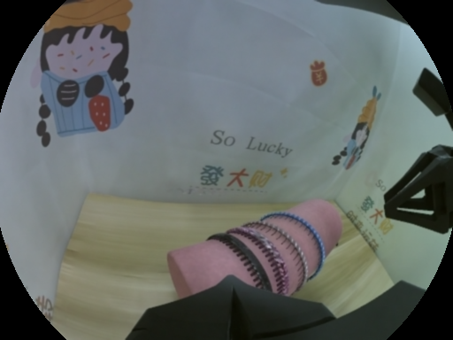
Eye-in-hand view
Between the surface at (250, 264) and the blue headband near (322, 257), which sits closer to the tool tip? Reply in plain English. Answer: The surface at (250, 264) is nearest.
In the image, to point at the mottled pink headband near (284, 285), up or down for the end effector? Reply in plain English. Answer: It has to go down to point at the mottled pink headband near (284, 285).
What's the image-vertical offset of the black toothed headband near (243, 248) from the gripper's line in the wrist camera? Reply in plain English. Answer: Looks like 7 millimeters up.
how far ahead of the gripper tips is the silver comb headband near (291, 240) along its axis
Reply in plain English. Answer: Something like 68 millimeters.
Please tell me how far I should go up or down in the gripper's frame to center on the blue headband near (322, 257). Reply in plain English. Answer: The gripper's vertical error to the blue headband near (322, 257), expressed in its own frame, is 31 millimeters down.
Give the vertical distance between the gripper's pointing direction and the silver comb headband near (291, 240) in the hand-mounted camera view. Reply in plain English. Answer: Offset is 5 millimeters up.
